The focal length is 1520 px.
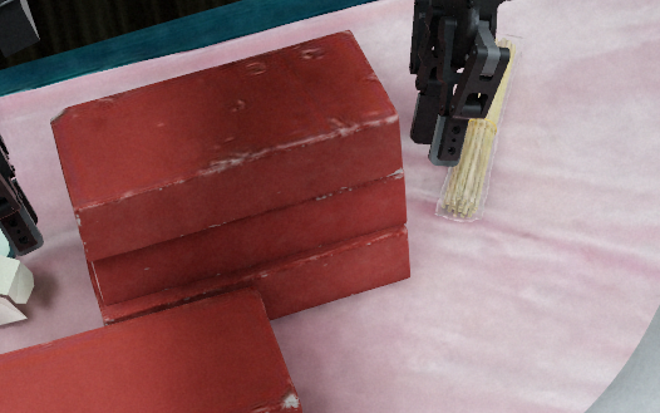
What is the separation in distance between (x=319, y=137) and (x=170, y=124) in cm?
11.1

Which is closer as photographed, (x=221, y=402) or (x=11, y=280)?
(x=221, y=402)

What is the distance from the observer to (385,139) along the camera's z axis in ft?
3.602

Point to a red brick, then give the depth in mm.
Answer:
[183,264], 1120 mm

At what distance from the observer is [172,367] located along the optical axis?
1080mm

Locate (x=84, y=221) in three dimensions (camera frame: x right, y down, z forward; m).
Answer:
(-0.170, 0.010, 1.056)

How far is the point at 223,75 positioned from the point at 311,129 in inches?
3.70

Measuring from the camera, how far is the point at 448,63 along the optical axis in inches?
41.73

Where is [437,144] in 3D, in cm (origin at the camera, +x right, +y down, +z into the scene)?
(7.6, -4.4, 108.4)

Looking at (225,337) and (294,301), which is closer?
(225,337)

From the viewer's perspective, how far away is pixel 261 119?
109.8 centimetres

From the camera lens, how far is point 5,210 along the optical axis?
103.9cm

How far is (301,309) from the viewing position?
3.865ft

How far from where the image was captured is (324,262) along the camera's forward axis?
1152 mm

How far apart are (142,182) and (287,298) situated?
0.549 ft

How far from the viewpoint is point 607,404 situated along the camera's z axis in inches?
24.58

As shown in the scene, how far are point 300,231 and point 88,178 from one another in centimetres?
16.6
